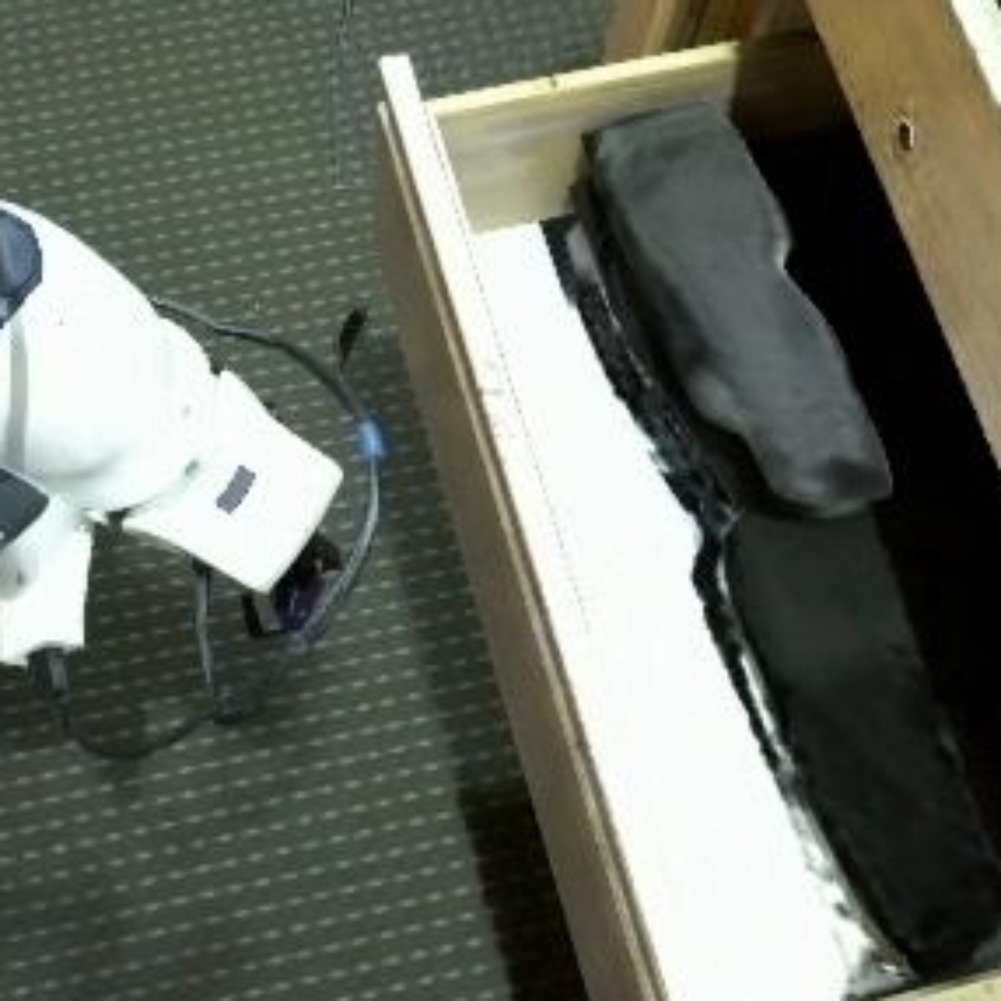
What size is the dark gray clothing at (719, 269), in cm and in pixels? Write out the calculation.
Actual size ≈ 29.5 cm
Opposite edges: (650, 108), (825, 517)
Apparent size = √((825 − 650)² + (517 − 108)²) = 445 px
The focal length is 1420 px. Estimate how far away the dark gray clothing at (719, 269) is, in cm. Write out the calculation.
Distance from the camera = focal length × actual size ÷ apparent size = 1420 × 29.5 ÷ 445 = 94.1 cm
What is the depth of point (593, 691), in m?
0.723
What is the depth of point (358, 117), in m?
1.753
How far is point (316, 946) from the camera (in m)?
1.390
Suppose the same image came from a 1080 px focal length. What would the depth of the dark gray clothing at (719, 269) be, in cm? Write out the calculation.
Distance from the camera = focal length × actual size ÷ apparent size = 1080 × 29.5 ÷ 445 = 71.6 cm
